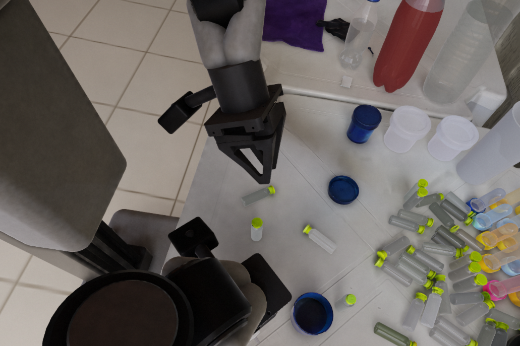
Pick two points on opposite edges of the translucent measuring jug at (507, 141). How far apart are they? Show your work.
Real size ≈ 8.4 cm
Edges: (497, 122), (518, 162)
Size in pixels = sqrt((518 - 497)^2 + (162 - 122)^2) = 45 px
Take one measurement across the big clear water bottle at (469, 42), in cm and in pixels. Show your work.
Real size ≈ 9.2 cm
Edges: (451, 30), (488, 56)
Size in pixels = sqrt((488 - 451)^2 + (56 - 30)^2) = 45 px
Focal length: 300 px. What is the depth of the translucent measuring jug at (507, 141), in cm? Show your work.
Depth = focal length * real size / size in pixels = 300 * 8.4 / 45 = 56.0 cm
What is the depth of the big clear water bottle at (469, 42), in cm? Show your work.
Depth = focal length * real size / size in pixels = 300 * 9.2 / 45 = 61.3 cm
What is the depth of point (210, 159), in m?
0.593
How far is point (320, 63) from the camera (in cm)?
76.9
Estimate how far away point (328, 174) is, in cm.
60.5
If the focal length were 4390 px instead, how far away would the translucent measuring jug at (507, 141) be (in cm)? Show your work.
Depth = focal length * real size / size in pixels = 4390 * 8.4 / 45 = 819.5 cm
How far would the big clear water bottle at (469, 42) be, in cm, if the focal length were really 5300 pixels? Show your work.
Depth = focal length * real size / size in pixels = 5300 * 9.2 / 45 = 1083.6 cm
